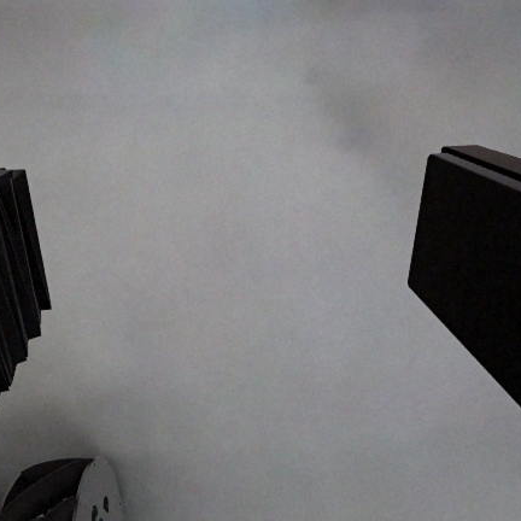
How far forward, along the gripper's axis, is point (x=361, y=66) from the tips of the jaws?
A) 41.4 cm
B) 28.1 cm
A) 41.4 cm
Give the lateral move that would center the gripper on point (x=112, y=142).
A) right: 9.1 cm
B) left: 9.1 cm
B) left: 9.1 cm
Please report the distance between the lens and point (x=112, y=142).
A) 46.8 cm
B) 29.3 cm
A) 46.8 cm
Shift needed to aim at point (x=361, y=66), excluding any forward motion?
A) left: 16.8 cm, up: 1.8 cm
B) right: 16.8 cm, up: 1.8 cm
B) right: 16.8 cm, up: 1.8 cm
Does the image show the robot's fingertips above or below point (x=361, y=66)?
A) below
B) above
A) below
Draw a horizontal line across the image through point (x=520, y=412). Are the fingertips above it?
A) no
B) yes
B) yes
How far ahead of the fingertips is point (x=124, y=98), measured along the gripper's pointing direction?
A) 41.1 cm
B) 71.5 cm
A) 41.1 cm
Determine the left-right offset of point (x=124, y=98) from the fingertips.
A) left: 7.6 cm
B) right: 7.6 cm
A) left: 7.6 cm
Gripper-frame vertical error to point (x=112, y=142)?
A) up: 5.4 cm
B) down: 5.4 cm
B) down: 5.4 cm
